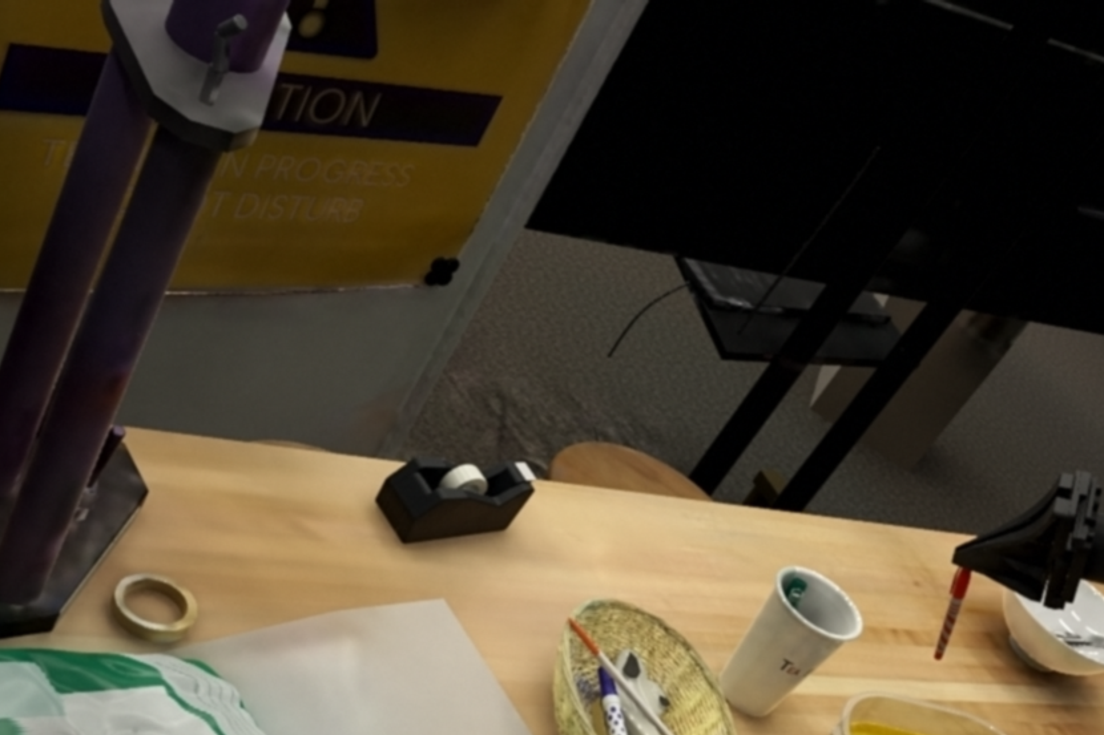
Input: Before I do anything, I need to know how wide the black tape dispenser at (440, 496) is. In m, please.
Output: 0.07
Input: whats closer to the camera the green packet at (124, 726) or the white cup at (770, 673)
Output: green packet
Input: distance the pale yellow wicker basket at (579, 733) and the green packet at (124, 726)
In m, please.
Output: 0.39
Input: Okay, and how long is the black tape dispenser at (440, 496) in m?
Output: 0.15
